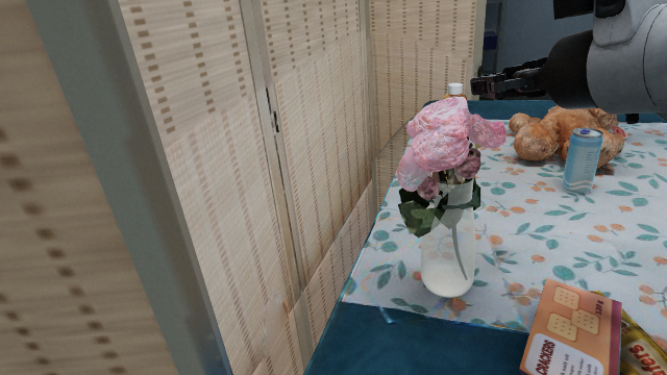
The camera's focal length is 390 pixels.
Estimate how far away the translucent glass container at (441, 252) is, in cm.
56.0
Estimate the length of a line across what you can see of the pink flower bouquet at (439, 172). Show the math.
Real size ~ 18.8 cm
Edges: (414, 235), (466, 106)
Size in the image = sqrt((466 - 414)**2 + (235 - 106)**2) = 139 px
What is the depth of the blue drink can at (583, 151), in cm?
81.0
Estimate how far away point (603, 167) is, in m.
0.927
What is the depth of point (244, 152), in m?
0.712
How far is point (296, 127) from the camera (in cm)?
86.5
